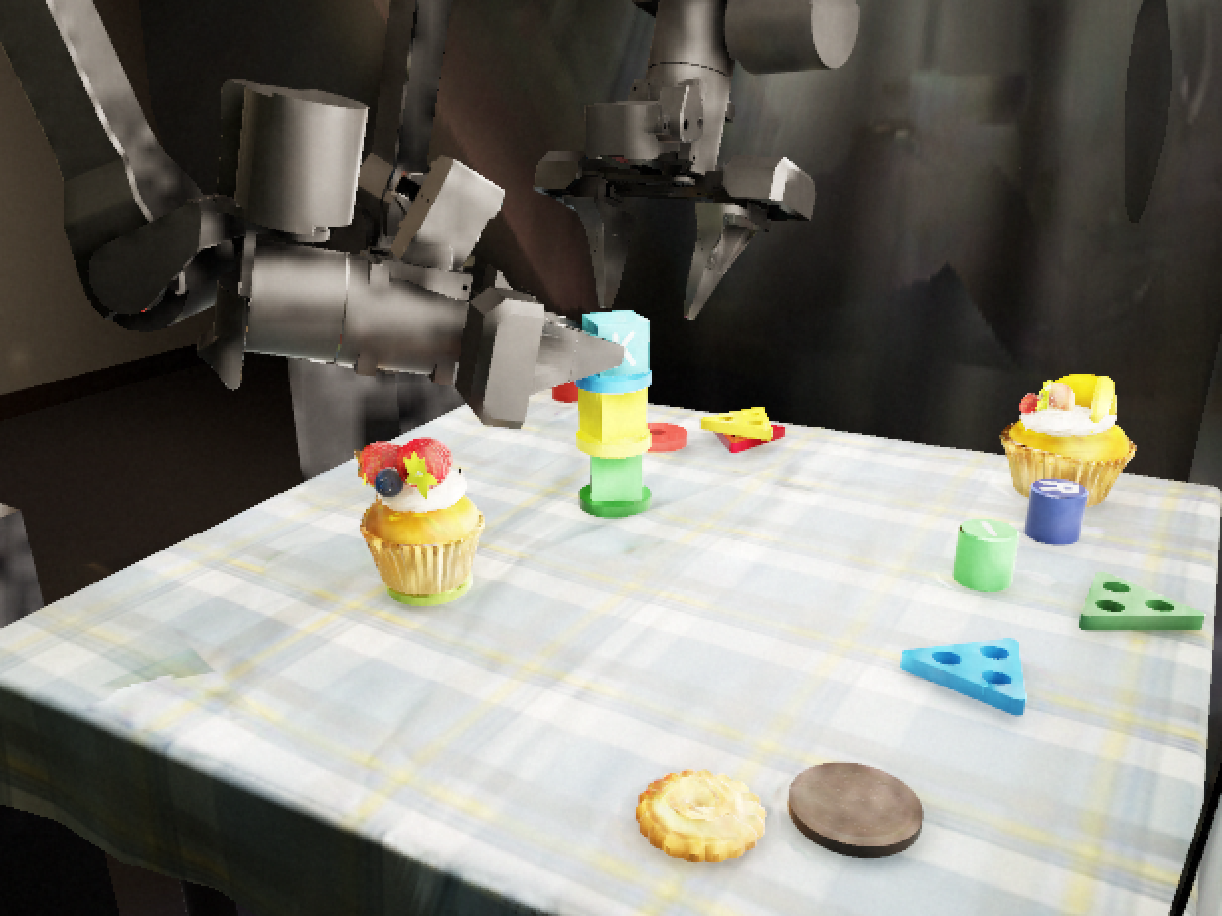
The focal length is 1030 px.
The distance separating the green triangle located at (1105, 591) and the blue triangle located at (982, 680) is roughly 0.119 meters.
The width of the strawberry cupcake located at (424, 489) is 0.060 meters.
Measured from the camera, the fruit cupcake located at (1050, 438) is 0.592 meters away.
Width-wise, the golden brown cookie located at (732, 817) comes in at 0.044 meters.
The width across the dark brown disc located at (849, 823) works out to 0.045 meters.
